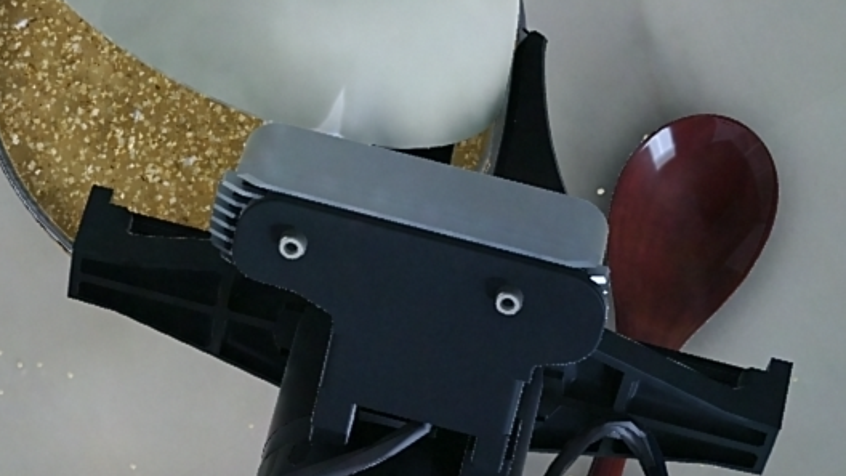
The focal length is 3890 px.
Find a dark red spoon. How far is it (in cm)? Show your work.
Position in the image: (694, 197)
Opposite edges: (610, 204), (759, 254)
Size in the image = √((759 - 610)² + (254 - 204)²) = 157 px
Actual size ≈ 4.1 cm
Distance = focal length × actual size / size in the image = 3890 × 4.1 / 157 = 101.6 cm
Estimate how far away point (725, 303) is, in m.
1.025
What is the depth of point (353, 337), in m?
0.803
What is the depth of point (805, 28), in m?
1.038
